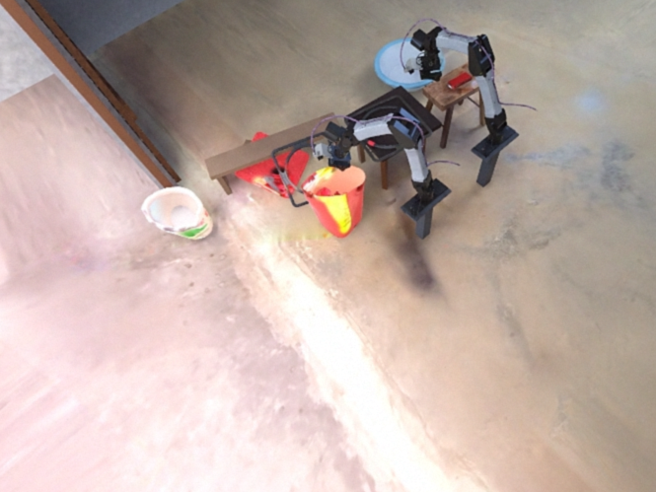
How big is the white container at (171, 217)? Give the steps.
Real span ≈ 33.7 cm
Opposite edges: (144, 201), (211, 220)
Span in pixels = √((211 - 144)² + (220 - 201)²) = 70 px
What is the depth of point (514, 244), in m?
2.002
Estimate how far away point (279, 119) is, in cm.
247.4
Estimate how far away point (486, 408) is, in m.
1.691
